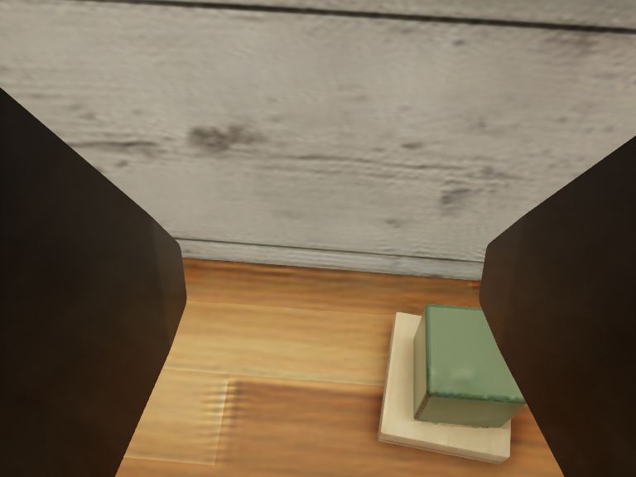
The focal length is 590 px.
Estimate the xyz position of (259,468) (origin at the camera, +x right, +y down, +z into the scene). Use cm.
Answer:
(-2.0, 7.7, 19.7)

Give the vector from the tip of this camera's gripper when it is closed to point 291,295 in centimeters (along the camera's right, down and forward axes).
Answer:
(-1.3, 1.7, 12.7)

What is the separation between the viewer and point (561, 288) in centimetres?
7.2

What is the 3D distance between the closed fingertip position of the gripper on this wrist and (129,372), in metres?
0.040

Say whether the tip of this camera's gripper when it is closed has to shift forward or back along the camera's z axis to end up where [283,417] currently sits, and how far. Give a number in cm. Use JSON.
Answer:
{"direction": "forward", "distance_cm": 10.3}

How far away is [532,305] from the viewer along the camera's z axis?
0.264 feet

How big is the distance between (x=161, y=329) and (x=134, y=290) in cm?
1.4

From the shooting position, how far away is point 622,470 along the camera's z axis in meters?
0.060

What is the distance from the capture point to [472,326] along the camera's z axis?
17.8 centimetres

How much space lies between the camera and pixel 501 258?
92 millimetres

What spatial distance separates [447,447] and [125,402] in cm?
14.2

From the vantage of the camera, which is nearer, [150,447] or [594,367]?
[594,367]

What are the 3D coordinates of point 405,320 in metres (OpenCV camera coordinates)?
(0.031, 0.029, 0.212)

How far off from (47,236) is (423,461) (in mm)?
174

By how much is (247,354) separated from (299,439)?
3.6cm

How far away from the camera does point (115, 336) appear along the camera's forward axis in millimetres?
71

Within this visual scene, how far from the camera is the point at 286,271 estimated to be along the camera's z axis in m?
0.236

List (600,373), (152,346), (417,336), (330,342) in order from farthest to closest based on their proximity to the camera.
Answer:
1. (330,342)
2. (417,336)
3. (152,346)
4. (600,373)

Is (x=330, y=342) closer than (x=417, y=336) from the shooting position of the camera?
No

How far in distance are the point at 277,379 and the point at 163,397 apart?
4.1 centimetres

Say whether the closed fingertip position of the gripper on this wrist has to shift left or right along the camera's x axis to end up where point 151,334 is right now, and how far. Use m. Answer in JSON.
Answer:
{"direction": "left", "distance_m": 0.026}

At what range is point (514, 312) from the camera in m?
0.087

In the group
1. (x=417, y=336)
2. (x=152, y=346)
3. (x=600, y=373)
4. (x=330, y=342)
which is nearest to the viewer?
(x=600, y=373)

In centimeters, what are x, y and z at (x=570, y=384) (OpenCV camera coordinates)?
(3.0, 1.7, 7.0)

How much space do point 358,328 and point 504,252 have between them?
0.137 metres

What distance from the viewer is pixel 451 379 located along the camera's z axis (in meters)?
0.170

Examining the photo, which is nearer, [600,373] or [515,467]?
[600,373]
